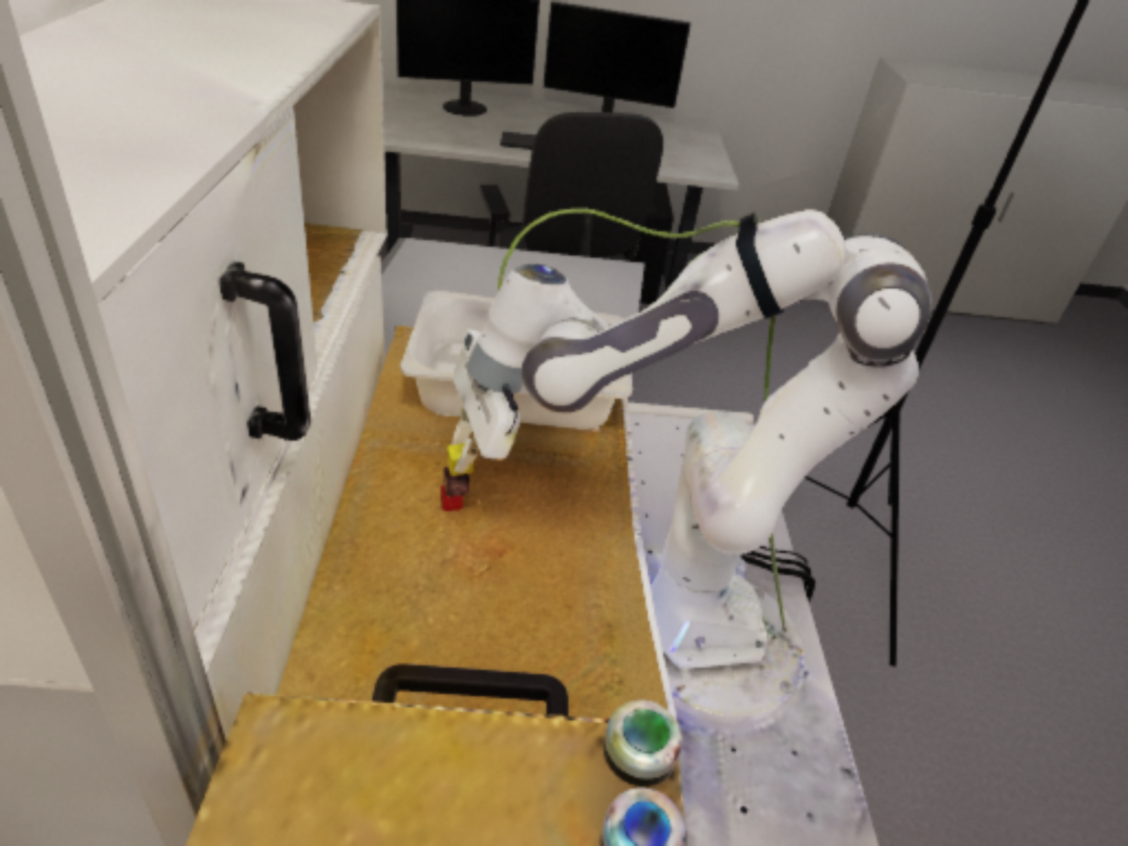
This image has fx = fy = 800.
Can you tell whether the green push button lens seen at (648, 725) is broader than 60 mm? no
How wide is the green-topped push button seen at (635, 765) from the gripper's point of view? 73 mm
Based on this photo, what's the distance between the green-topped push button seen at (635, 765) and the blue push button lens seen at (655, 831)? 62 mm
